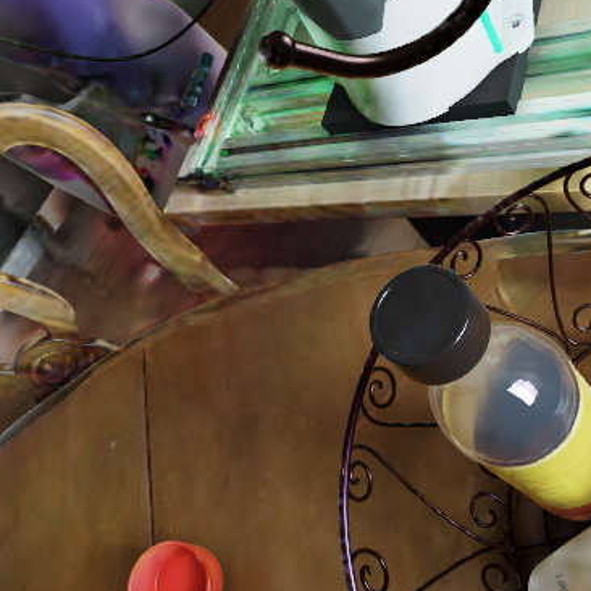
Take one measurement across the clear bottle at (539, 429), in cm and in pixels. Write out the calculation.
Physical span ≈ 5.6 cm
Opposite edges: (496, 474), (586, 382)
Span in pixels = √((586 − 496)² + (474 − 382)²) = 129 px
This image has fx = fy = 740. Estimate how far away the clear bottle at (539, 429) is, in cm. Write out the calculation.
Distance = focal length × physical span / span in pixels = 740 × 5.6 / 129 = 32.1 cm
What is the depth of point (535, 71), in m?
0.582
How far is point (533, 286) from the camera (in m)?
0.486
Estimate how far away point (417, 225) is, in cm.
68.0
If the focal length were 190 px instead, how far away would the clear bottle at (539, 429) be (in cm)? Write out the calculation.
Distance = focal length × physical span / span in pixels = 190 × 5.6 / 129 = 8.2 cm
